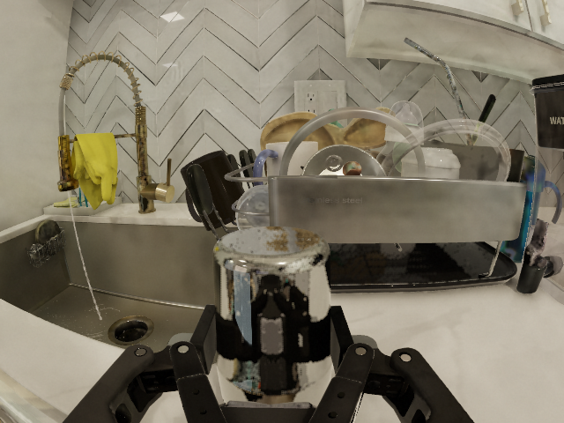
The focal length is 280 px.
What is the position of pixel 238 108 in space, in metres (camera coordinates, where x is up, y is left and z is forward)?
(0.259, 0.110, 0.671)

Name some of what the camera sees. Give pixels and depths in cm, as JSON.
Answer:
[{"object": "faucet", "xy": [145, 184], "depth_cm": 64.1}, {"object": "dish rack", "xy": [374, 197], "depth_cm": 24.5}, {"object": "scrubbing sponge", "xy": [51, 230], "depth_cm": 61.7}]

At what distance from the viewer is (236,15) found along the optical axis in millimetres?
605

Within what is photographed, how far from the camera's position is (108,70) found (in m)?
0.679

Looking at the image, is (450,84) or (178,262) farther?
(178,262)

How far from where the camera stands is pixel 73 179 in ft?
1.591

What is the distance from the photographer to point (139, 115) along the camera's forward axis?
602 millimetres

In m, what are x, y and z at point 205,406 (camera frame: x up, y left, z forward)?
(-0.063, 0.024, 0.073)

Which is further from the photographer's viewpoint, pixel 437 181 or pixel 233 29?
pixel 233 29

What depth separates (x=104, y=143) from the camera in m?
0.522

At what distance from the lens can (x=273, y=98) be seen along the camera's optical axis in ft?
2.147

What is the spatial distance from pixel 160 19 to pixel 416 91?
731 mm

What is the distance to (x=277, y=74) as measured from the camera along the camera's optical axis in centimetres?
63.8

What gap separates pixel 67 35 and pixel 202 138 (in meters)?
0.709

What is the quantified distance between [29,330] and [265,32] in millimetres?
750

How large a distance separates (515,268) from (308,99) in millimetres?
558

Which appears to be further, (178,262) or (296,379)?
(178,262)

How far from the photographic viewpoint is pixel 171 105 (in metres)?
0.688
